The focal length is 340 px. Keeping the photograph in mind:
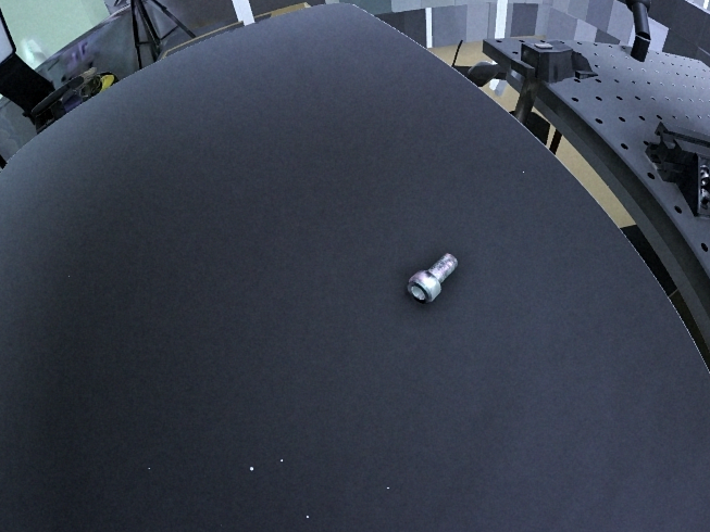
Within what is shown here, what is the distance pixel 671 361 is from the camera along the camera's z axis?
0.346 ft

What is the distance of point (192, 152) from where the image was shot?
9.09 inches

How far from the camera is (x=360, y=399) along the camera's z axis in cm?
12.4

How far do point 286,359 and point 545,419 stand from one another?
4.21 inches

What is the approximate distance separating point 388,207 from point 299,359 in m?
0.088

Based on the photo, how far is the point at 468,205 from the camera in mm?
167

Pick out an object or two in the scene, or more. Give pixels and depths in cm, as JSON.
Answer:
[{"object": "bolt", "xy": [427, 286], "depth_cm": 13.1}]

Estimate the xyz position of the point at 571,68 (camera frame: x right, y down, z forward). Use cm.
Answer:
(18.8, -17.2, 22.0)

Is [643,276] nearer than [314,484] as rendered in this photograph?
No

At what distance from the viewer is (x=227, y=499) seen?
0.105m

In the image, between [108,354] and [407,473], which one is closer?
[407,473]

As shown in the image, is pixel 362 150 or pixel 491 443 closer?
pixel 491 443

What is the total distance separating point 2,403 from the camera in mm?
132

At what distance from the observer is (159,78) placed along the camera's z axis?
0.358 meters

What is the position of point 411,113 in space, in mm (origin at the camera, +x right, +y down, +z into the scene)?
(39, -106, 218)

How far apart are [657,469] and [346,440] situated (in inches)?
5.27

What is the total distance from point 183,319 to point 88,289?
90 mm

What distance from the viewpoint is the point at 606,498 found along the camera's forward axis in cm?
8.4
